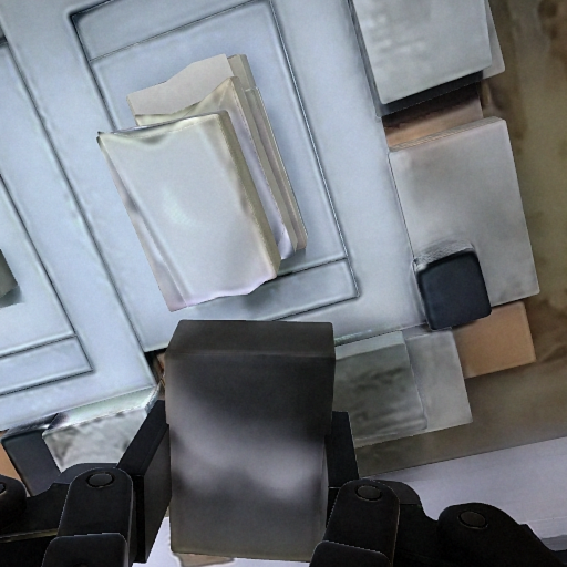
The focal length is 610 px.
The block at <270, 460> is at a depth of 14.8cm.
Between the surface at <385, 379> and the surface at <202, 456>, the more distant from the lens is the surface at <385, 379>.
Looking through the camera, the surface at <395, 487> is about 12.8cm away.
